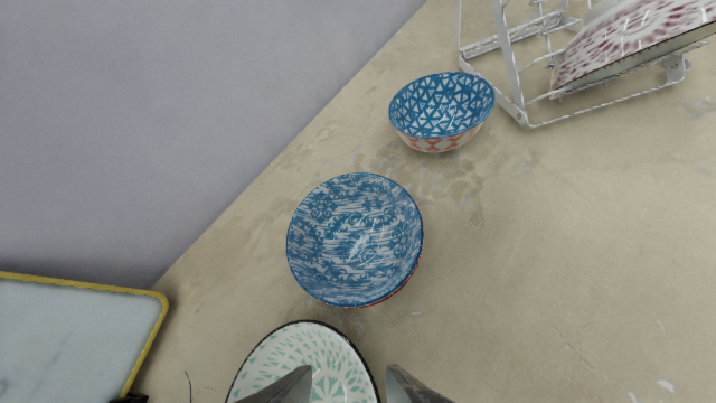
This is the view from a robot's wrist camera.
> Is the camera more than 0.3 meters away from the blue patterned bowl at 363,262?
nope
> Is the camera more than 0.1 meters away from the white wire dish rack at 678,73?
yep
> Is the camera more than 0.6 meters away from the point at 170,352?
nope
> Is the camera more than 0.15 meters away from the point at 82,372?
yep
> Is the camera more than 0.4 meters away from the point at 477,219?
nope
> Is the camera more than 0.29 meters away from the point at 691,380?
nope
